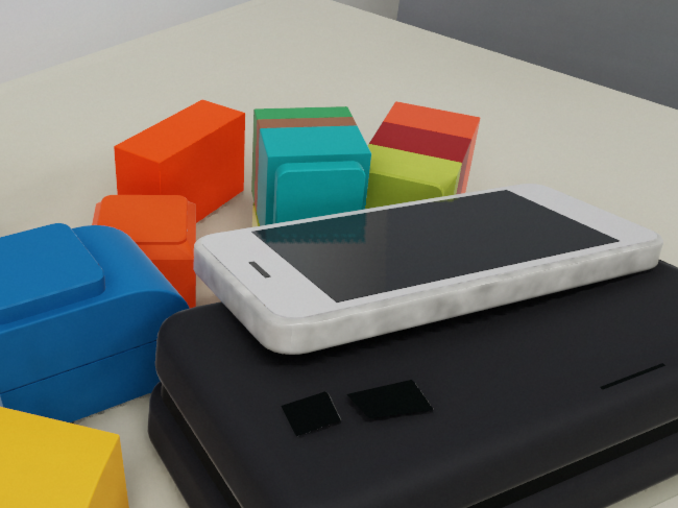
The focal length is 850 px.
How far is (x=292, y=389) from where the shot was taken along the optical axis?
187 mm

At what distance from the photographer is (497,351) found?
8.19 inches

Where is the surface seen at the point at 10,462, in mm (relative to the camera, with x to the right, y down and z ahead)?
(-65, 41, 165)

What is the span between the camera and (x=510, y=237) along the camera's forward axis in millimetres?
239

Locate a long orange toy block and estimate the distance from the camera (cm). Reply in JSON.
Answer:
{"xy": [169, 149], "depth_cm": 27.3}

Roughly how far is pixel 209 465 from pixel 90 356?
0.042 metres

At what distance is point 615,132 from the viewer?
1.284ft

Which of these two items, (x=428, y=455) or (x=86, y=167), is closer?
(x=428, y=455)

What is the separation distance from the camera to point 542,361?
0.669 feet

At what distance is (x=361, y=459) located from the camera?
0.560 ft

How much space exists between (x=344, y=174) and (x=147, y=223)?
0.199ft

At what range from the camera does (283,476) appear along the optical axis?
165 mm

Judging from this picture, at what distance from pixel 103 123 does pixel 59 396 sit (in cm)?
18.0

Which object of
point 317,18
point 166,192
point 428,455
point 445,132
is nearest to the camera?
point 428,455

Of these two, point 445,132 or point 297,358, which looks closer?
point 297,358

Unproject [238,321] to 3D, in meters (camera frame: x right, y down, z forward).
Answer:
(-0.024, 0.016, 0.204)

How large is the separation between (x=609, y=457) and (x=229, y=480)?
8.9cm

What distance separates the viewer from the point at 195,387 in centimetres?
18.6
